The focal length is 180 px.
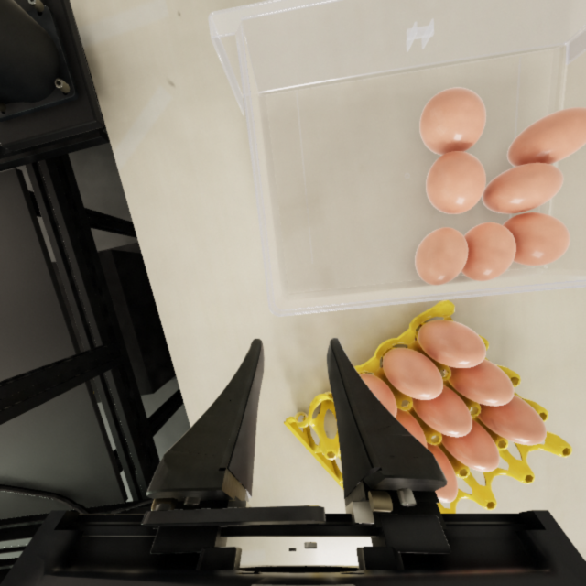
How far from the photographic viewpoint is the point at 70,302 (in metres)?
0.255

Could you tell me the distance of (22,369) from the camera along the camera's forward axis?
0.860ft

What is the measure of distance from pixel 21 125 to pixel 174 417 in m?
1.347

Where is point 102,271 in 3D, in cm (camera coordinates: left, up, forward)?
(28.7, 3.2, 27.7)

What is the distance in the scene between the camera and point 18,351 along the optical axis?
10.21 inches

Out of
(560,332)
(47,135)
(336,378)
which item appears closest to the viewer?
(336,378)

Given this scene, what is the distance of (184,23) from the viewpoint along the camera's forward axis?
20.2cm

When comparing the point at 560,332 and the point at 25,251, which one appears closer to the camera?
the point at 560,332

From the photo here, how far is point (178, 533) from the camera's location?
58 millimetres

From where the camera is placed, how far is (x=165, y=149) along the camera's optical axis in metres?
0.217

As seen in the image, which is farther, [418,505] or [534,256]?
[534,256]

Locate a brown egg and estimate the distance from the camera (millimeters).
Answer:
(450, 257), 172 millimeters

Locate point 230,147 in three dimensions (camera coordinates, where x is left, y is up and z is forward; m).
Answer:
(0.073, 0.168, 0.214)

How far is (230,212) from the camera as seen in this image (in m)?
0.222

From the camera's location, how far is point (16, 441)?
0.275m

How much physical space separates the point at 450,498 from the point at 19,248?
56.5cm

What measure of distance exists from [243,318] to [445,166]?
0.850 feet

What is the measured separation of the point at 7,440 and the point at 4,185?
36.5cm
